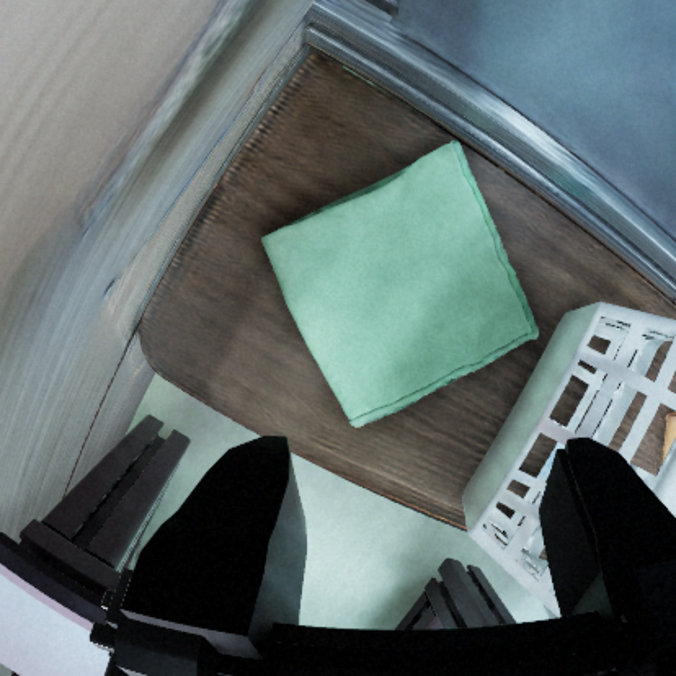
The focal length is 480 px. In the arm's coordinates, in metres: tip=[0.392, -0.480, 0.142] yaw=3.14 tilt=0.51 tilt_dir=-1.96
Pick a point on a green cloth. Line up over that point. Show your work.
Green cloth: at (364, 311)
Where the gripper would land: (354, 353)
Gap right in the image ~ 0.005 m
Gap up in the image ~ 0.019 m
Image right, in the arm's axes = (cos(yaw), sin(yaw)) = (cos(3.14), sin(3.14)) = (-1.000, 0.002)
Image up, in the arm's axes = (-sin(yaw), cos(yaw)) = (-0.002, -1.000)
Move = gap right * image right + gap up * image up = 0.005 * (-1.000, 0.002) + 0.019 * (-0.002, -1.000) = (-0.005, -0.019) m
New position = tip + move = (0.392, -0.480) + (-0.005, -0.019) = (0.387, -0.499) m
Distance to move = sqrt((-0.005)**2 + (-0.019)**2) = 0.01965 m
Lined up to begin with (within 0.02 m)? 0.01965 < 0.02, so yes
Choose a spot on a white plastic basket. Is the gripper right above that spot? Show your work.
White plastic basket: at (557, 363)
Where the gripper would land: (354, 353)
Gap right in the image ~ 0.082 m
Gap up in the image ~ -0.003 m
Image right, in the arm's axes = (cos(yaw), sin(yaw)) = (cos(3.14), sin(3.14)) = (-1.000, 0.002)
Image up, in the arm's axes = (-sin(yaw), cos(yaw)) = (-0.002, -1.000)
Move = gap right * image right + gap up * image up = 0.082 * (-1.000, 0.002) + (-0.003) * (-0.002, -1.000) = (-0.082, 0.003) m
New position = tip + move = (0.392, -0.480) + (-0.082, 0.003) = (0.310, -0.477) m
Distance to move = sqrt((-0.082)**2 + 0.003**2) = 0.082 m
Lined up (within 0.02 m)? 0.082 >= 0.02, so no
